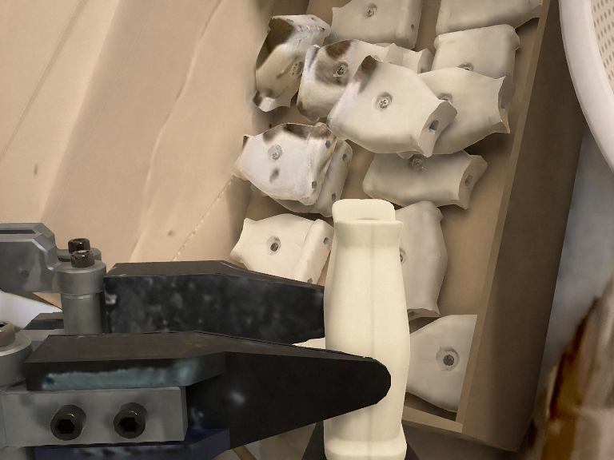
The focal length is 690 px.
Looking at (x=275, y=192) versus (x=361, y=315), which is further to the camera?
(x=275, y=192)

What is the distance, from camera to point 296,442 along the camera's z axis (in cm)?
29.6

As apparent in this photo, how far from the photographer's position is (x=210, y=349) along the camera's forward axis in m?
0.115

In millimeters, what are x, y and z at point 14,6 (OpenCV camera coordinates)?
(-137, -105, 324)

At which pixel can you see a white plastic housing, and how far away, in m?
[365, 235], 0.125 m

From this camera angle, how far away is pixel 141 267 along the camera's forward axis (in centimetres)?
16.1

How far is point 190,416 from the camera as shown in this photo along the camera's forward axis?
11.7 cm

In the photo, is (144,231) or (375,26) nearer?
(144,231)

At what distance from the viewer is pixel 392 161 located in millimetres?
298

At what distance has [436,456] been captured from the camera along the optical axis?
0.857 feet

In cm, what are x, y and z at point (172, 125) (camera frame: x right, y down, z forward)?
(-6.1, -4.7, 31.3)

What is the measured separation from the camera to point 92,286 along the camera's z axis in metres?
0.157

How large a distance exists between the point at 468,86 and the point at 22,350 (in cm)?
20.7

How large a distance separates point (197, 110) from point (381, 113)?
9.8 cm

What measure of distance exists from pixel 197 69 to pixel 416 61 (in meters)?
0.101

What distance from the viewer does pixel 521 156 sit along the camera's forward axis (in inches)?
8.67

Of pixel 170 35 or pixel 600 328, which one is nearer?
pixel 600 328

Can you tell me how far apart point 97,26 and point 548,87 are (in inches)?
7.20
